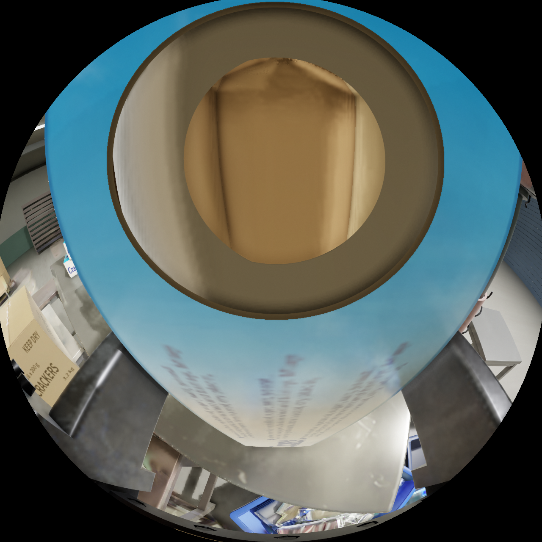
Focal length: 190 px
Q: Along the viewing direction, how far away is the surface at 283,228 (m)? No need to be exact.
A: That's 0.07 m.
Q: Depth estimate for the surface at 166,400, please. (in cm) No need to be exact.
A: The camera is 16 cm from the surface at 166,400.
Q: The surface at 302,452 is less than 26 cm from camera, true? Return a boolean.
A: true
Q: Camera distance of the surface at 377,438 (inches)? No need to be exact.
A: 5 in from the camera.
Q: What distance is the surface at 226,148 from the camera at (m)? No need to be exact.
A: It's roughly 0.05 m from the lens.
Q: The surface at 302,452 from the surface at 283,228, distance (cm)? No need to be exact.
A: It's about 20 cm.
